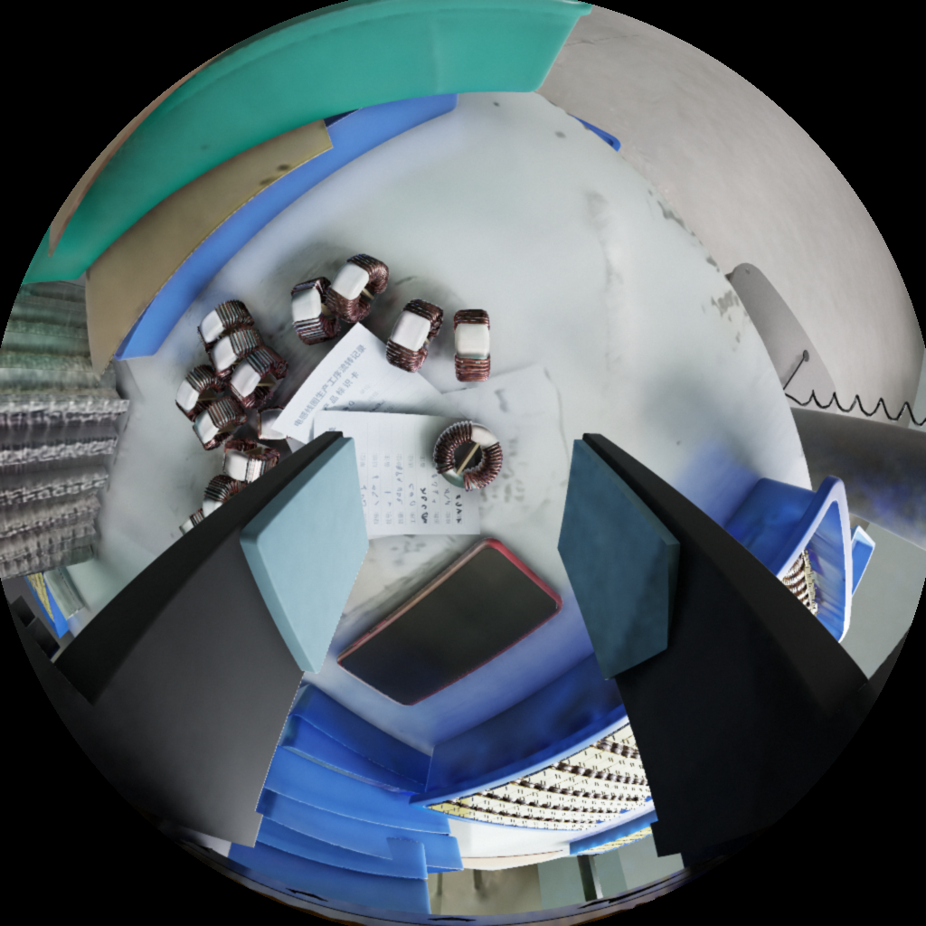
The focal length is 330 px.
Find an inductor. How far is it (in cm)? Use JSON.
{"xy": [482, 439], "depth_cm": 16.7}
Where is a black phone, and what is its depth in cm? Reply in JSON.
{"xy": [424, 647], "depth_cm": 21.0}
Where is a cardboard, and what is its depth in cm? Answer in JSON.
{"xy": [195, 203], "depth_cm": 10.7}
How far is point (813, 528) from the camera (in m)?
0.115
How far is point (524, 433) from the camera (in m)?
0.184
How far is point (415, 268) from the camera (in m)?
0.164
